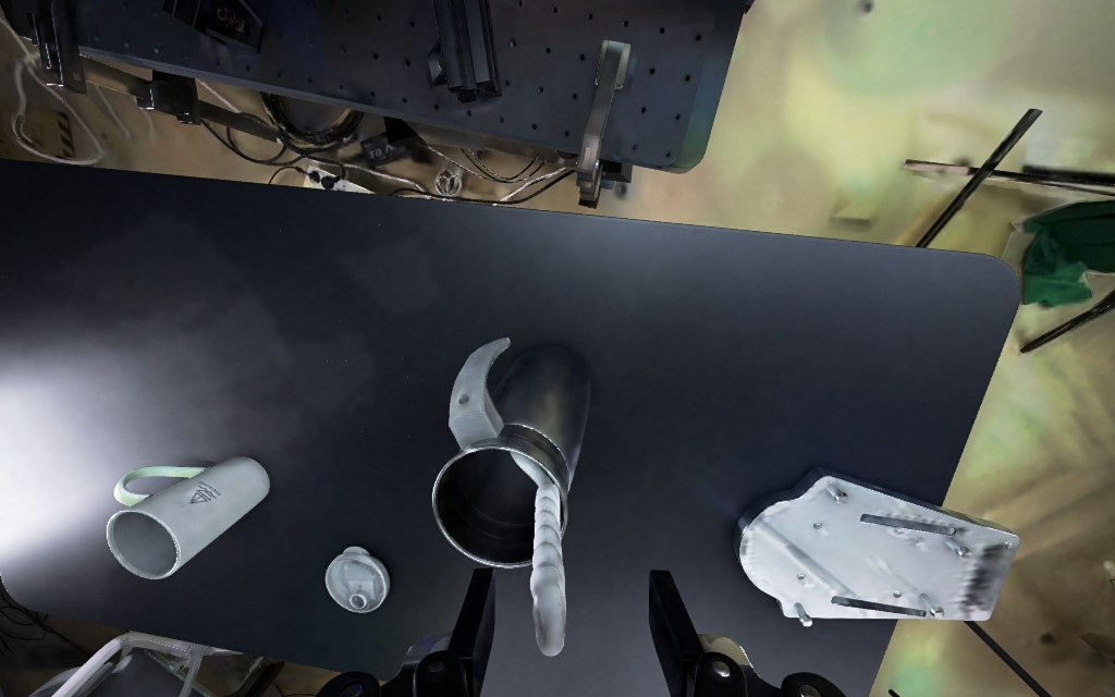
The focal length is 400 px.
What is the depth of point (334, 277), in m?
0.461
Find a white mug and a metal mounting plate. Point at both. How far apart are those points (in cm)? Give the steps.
White mug: pixel (172, 523), depth ≈ 41.7 cm
Metal mounting plate: pixel (890, 540), depth ≈ 44.1 cm
Gap across the image ≈ 76.3 cm
Depth gap = 44.1 - 41.7 = 2.4 cm
Total distance = √(gap across the image² + depth gap²) = √(76.3² + 2.4²) = 76.3 cm
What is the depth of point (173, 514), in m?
0.423
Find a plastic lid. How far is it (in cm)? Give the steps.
Pixel: (357, 582)
Opposite edges: (335, 558), (381, 603)
Span in the image = √((381 - 335)² + (603 - 558)²) = 64 px
True span ≈ 8.7 cm
Depth = focal length × true span / span in the image = 400 × 8.7 / 64 = 54.4 cm
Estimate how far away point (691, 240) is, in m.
0.410
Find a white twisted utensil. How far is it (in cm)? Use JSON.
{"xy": [541, 579], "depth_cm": 14.0}
